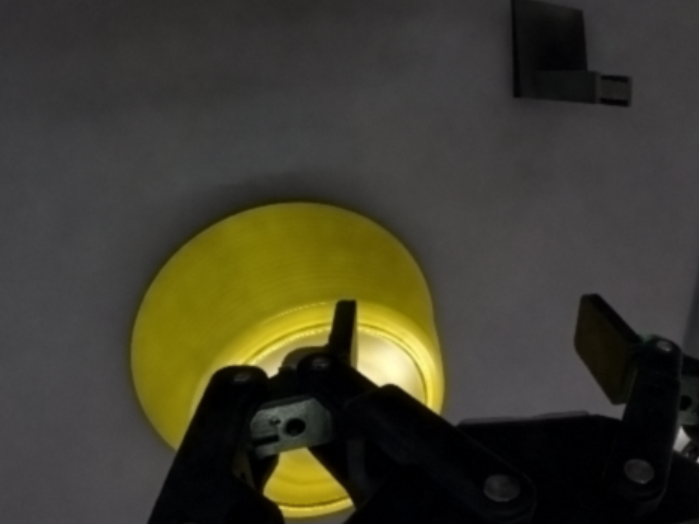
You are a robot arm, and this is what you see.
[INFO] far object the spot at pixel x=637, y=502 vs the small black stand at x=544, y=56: the small black stand at x=544, y=56
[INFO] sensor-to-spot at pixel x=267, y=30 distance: 209 mm
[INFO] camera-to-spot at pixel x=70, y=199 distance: 201 mm
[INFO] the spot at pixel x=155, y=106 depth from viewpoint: 203 mm
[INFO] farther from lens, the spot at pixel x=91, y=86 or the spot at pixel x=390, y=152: the spot at pixel x=390, y=152
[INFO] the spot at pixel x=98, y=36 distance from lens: 183 mm
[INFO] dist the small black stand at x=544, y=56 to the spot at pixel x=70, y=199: 267 mm
